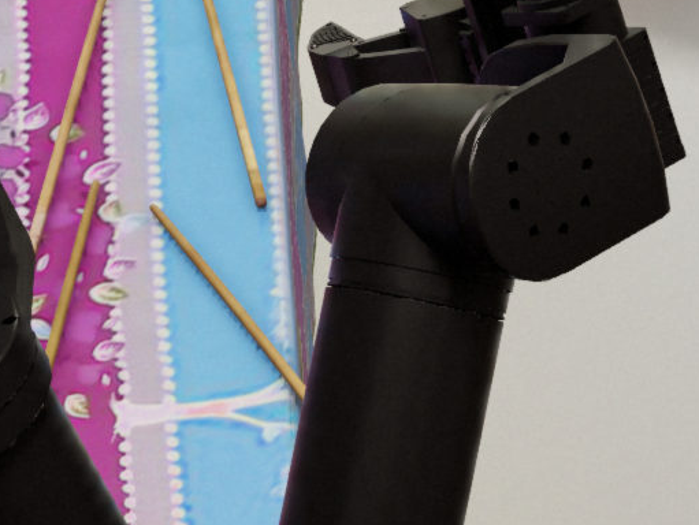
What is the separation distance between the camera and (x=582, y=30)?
122.4 cm

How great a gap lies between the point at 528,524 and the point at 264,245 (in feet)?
2.528

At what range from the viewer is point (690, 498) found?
2305 millimetres

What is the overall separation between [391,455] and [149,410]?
0.372m

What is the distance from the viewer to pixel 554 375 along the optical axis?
2390mm

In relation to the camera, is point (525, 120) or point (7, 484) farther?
point (525, 120)

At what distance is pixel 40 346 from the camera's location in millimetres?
1035

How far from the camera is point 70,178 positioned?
1620 millimetres

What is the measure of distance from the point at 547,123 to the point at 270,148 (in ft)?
1.615

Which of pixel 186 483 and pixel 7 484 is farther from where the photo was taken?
pixel 186 483

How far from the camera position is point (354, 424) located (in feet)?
3.841

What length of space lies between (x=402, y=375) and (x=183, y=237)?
432 millimetres

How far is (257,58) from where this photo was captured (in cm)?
166.7

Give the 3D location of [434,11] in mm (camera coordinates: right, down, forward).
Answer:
(38, -114, 1330)

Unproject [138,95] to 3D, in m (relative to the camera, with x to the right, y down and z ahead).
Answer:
(-0.119, -0.095, 1.656)

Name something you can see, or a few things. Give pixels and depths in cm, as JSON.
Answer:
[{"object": "wooden chopstick", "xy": [211, 11], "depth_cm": 168.2}]

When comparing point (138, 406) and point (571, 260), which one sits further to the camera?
point (138, 406)

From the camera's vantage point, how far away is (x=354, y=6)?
267.1 centimetres
